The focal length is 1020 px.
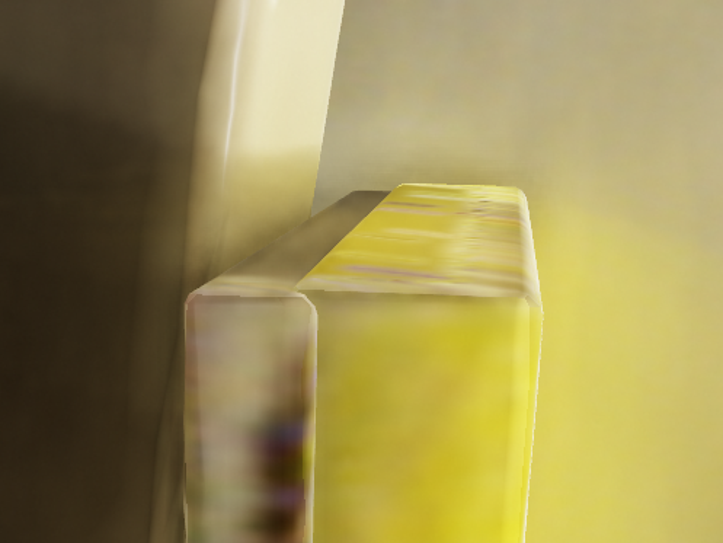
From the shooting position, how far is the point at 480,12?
148mm

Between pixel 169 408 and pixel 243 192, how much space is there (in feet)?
0.073

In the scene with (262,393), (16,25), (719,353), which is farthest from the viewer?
(719,353)

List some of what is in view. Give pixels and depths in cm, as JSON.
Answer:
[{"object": "yellow sponge", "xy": [296, 436], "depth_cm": 7.3}]

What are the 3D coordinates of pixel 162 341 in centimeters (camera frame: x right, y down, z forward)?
(-1.9, 0.7, 9.8)

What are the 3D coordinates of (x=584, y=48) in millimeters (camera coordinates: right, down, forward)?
(31, -31, 146)

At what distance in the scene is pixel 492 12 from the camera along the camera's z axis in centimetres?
14.8

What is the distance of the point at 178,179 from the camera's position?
0.095 meters

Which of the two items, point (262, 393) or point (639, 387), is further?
point (639, 387)

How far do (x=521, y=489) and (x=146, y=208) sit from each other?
4.4 cm

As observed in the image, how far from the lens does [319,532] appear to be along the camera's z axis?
77mm

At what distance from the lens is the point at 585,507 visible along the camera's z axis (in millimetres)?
152

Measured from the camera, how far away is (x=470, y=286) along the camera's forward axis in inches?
2.90

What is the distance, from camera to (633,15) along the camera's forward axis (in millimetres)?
144

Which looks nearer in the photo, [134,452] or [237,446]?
[237,446]

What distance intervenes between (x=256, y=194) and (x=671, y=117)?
0.069m

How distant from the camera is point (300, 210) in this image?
118 millimetres
